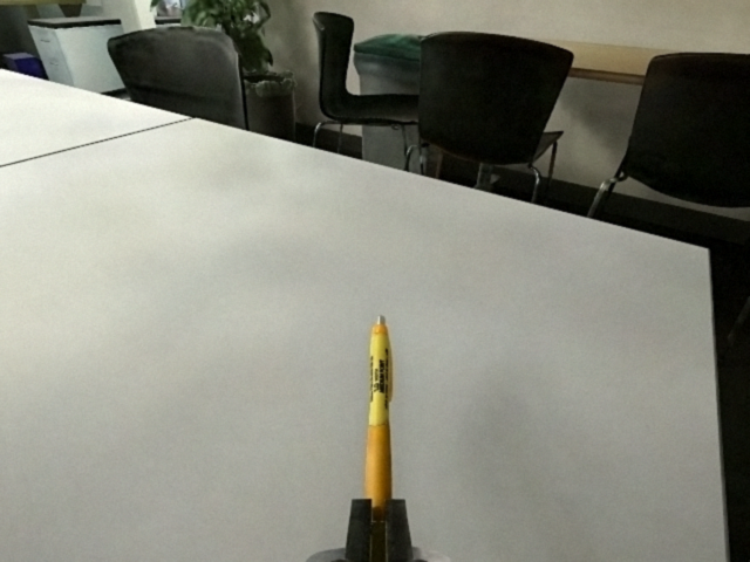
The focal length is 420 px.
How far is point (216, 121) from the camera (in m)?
1.129
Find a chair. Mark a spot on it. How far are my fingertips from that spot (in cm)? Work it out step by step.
Where the fingertips would meet: pixel (378, 525), depth ≈ 15.2 cm
Chair: pixel (471, 105), depth ≈ 130.8 cm
Forward = object depth - fingertip depth = 130.8 - 15.2 = 115.6 cm
Right of the fingertips ≈ 30.2 cm
Down from the fingertips ≈ -63.9 cm
Total distance = sqrt(forward^2 + right^2 + down^2) = sqrt(115.6^2 + 30.2^2 + (-63.9)^2) = 135.5 cm
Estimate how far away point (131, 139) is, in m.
0.620
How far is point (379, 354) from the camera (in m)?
0.220
